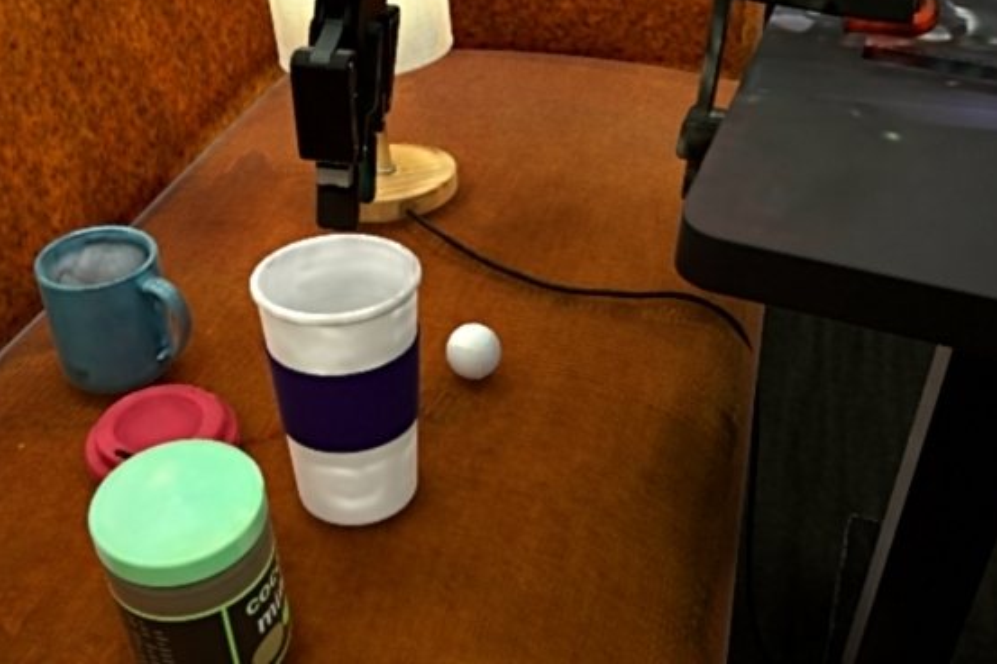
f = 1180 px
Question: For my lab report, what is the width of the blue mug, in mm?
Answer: 90 mm

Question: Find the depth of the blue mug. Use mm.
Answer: 765 mm

